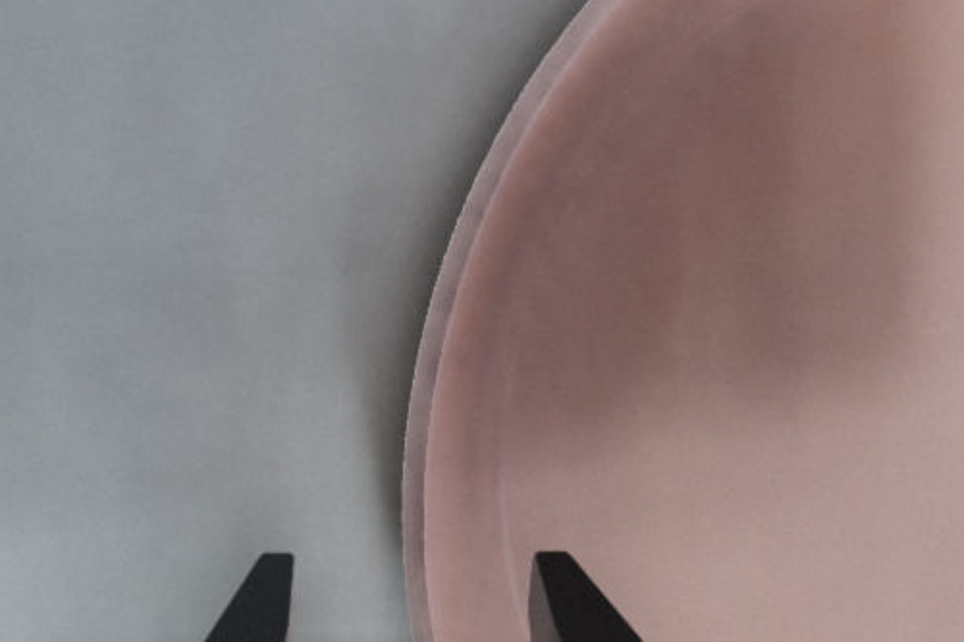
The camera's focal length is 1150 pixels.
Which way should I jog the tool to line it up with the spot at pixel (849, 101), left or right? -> Right
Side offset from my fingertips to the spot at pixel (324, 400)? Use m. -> 0.01 m left
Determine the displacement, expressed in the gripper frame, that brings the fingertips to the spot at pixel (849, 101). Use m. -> 0.07 m right, 0.04 m up, 0.06 m forward
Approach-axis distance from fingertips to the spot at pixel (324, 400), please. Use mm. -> 35 mm
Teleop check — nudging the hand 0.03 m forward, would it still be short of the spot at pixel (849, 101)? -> Yes
